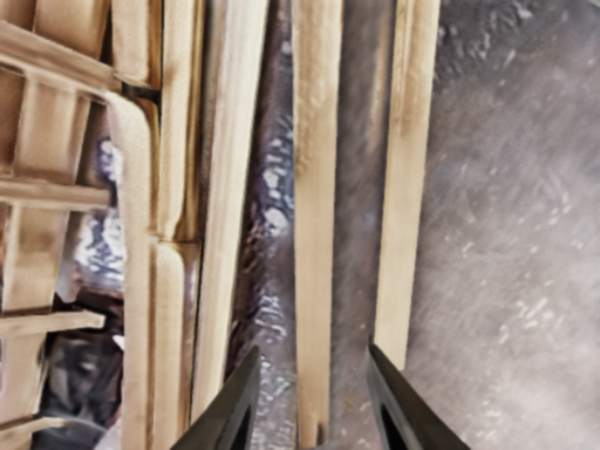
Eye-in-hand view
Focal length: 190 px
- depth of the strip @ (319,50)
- approximately 10.9 cm
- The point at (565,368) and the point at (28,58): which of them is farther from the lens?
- the point at (565,368)
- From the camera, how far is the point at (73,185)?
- approximately 13.1 cm
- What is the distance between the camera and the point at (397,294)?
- approximately 13.5 cm
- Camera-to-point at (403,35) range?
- approximately 10.5 cm
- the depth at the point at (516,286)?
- approximately 14.6 cm
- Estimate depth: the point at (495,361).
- approximately 15.8 cm
